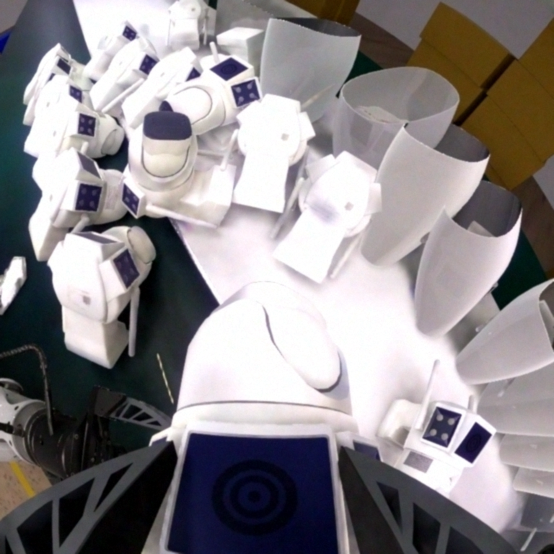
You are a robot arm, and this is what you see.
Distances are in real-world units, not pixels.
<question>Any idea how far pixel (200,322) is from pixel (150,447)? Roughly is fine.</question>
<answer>About 34 centimetres apart.</answer>
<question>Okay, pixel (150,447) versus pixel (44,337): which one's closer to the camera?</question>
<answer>Closer: pixel (150,447)</answer>
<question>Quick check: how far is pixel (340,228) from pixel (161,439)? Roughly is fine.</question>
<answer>I'd say 31 centimetres.</answer>
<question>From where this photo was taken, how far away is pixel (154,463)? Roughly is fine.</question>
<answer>6 centimetres from the camera.</answer>
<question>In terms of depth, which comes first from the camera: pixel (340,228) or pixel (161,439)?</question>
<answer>pixel (161,439)</answer>
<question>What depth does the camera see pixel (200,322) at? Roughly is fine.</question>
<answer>Maybe 40 centimetres.</answer>
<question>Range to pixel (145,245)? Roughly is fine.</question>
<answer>Roughly 35 centimetres.</answer>
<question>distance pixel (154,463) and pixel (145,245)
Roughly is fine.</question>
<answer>I'd say 34 centimetres.</answer>
